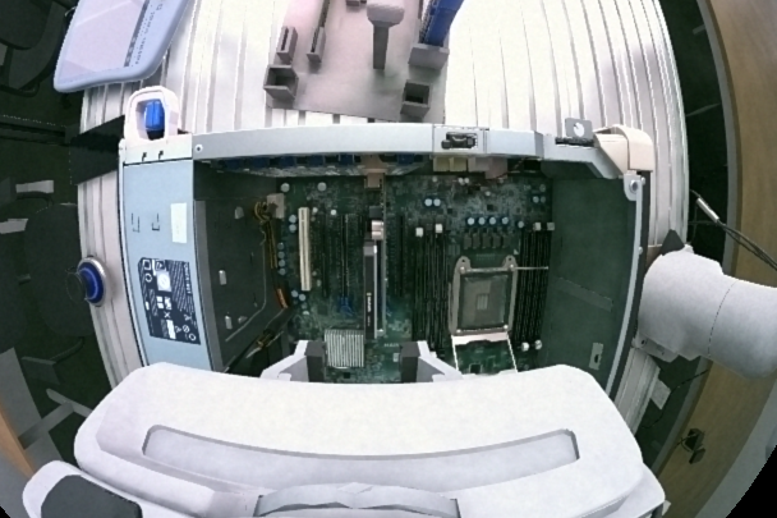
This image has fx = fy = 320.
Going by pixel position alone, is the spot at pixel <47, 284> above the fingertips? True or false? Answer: True.
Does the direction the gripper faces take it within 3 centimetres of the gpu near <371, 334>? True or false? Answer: False.
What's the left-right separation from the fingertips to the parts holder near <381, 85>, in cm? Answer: 1.8 centimetres right.
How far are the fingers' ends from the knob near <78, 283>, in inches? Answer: Around 16.9 inches.
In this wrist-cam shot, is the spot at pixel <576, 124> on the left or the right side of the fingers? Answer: Right.
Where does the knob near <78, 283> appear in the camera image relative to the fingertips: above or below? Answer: Above.
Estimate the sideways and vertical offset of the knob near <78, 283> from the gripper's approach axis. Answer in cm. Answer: 40.1 centimetres left, then 4.5 centimetres down.
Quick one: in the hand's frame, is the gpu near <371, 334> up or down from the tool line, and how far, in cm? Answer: 4.9 centimetres down.
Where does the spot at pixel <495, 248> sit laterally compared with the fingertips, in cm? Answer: 14.5 centimetres right.
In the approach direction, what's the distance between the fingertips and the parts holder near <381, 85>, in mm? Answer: Around 213 millimetres.
